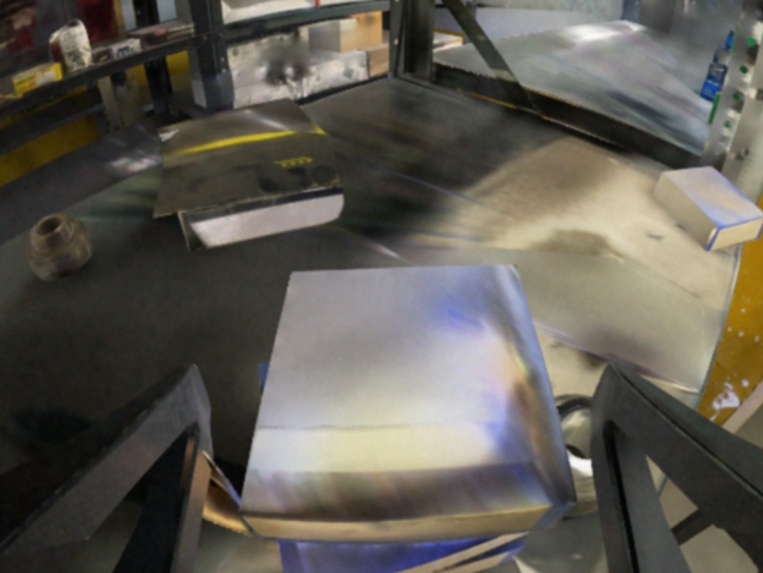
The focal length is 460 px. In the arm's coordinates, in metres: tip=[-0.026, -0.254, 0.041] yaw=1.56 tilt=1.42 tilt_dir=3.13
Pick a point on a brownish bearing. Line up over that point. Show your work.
Brownish bearing: at (48, 246)
Going straight down, the gripper lands at: (400, 406)
Offset right in the image ≈ -0.210 m
Offset up in the image ≈ 0.128 m
Image right, in the arm's axes = (cos(yaw), sin(yaw)) = (cos(1.56), sin(1.56)) = (0.011, 1.000)
Image up, in the arm's axes = (-sin(yaw), cos(yaw)) = (-1.000, 0.011)
Move = offset right * image right + offset up * image up = -0.210 * (0.011, 1.000) + 0.128 * (-1.000, 0.011) = (-0.130, -0.209) m
Goal = tip + move = (-0.026, -0.254) + (-0.130, -0.209) = (-0.156, -0.463) m
Length of the move = sqrt((-0.130)^2 + (-0.209)^2) = 0.246 m
Lined up before the move (within 0.02 m)? 0.246 >= 0.02, so no
